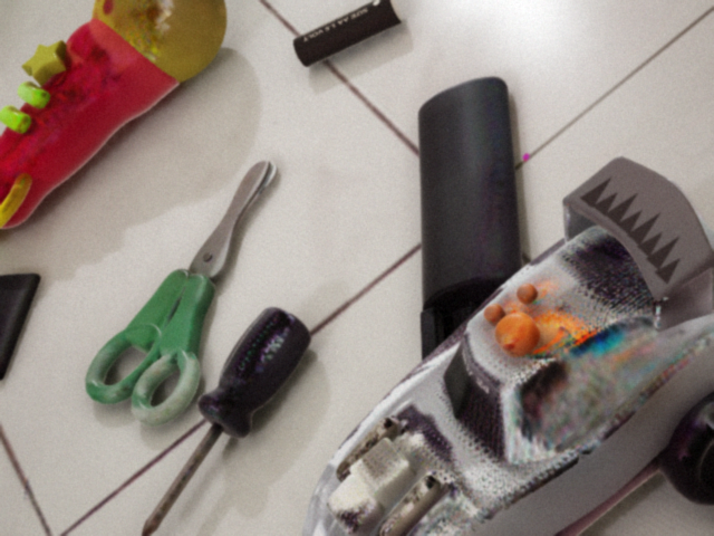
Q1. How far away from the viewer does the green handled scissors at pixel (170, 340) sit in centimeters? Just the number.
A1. 65.6

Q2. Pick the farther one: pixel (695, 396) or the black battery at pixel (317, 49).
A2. black battery at pixel (317, 49)

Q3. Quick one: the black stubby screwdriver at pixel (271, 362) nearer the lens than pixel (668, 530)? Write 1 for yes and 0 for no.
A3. 0

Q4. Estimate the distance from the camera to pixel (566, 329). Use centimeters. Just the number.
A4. 47.1

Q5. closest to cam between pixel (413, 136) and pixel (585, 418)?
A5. pixel (585, 418)

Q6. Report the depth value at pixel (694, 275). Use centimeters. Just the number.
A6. 45.7

